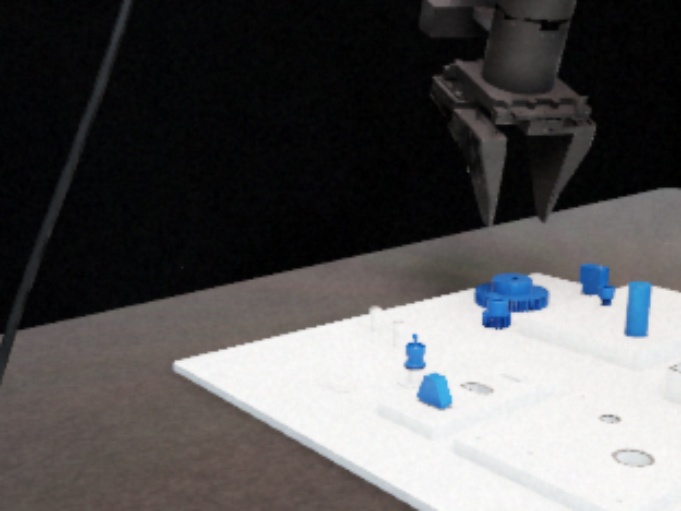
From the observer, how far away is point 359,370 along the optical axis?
24.03 inches

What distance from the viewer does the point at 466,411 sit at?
51.8cm

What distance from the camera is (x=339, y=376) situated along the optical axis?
59.9 cm

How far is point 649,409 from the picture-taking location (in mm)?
539

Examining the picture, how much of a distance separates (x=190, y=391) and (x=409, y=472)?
188 mm

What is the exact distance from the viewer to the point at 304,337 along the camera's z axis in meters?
0.680

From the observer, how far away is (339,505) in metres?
0.442

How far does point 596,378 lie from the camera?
0.589 meters

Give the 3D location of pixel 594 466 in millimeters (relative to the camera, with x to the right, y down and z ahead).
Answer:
(128, 106, 448)

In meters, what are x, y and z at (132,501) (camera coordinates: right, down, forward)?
(-0.105, 0.124, 0.449)

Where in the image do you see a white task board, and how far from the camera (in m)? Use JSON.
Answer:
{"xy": [623, 426], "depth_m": 0.494}

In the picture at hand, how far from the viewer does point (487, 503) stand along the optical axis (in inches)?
16.93

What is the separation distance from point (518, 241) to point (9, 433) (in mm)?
645

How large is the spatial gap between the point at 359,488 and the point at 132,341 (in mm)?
295
